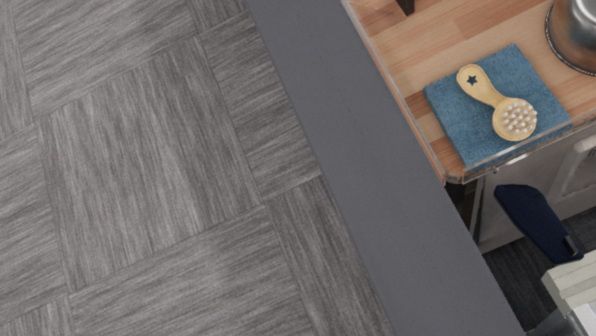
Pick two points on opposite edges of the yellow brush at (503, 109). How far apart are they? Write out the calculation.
Actual span ≈ 9.7 cm
Edge pixels: (462, 68), (529, 135)
Span in pixels = √((529 - 462)² + (135 - 68)²) = 95 px
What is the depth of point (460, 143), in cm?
55.6
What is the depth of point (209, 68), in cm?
135.8
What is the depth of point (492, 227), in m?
0.852
